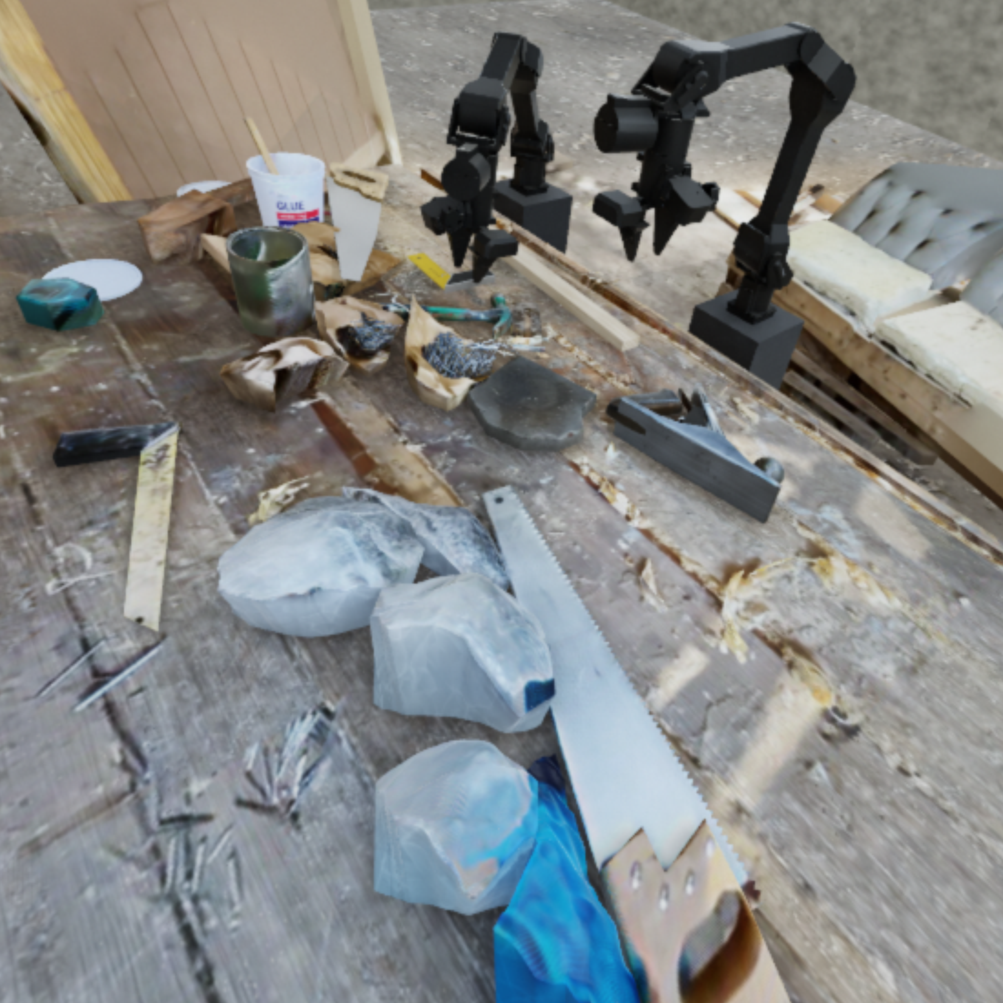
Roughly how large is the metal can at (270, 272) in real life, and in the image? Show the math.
Real size ≈ 15.5 cm
Opposite edges: (263, 226), (281, 335)
Apparent size = sqrt((281 - 263)^2 + (335 - 226)^2) = 110 px
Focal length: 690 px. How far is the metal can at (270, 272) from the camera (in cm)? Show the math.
Distance from the camera = focal length * real size / apparent size = 690 * 15.5 / 110 = 97.2 cm
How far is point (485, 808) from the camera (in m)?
0.449
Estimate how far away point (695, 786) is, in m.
0.543
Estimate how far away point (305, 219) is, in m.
1.186
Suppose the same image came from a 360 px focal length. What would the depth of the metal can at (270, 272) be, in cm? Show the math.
Distance from the camera = focal length * real size / apparent size = 360 * 15.5 / 110 = 50.7 cm
